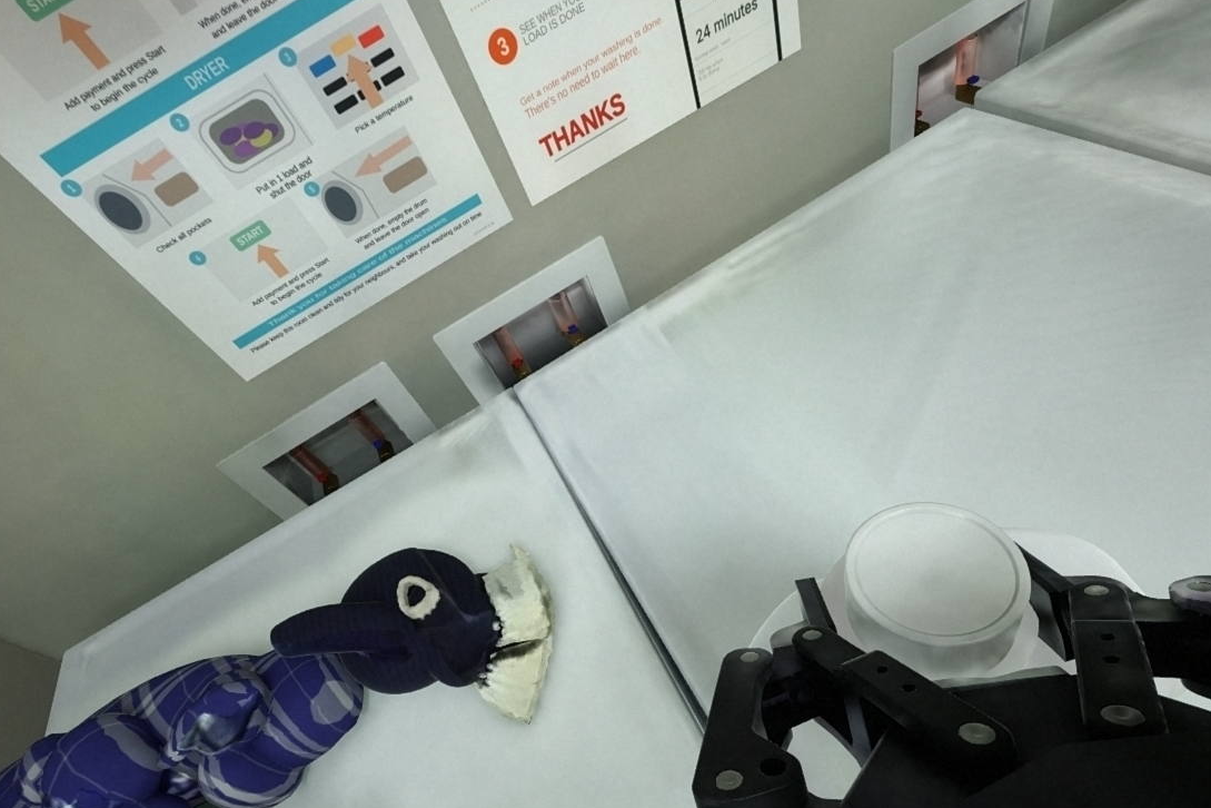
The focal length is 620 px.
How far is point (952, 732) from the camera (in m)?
0.124
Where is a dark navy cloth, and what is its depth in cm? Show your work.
Location: (434, 600)
Edge pixels: (400, 694), (430, 549)
Apparent span = sqrt((430 - 400)**2 + (694 - 549)**2) = 148 px
True span ~ 13.1 cm
Depth = focal length * true span / apparent span = 620 * 13.1 / 148 = 54.9 cm
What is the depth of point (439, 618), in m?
0.518
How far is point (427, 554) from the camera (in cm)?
60.2
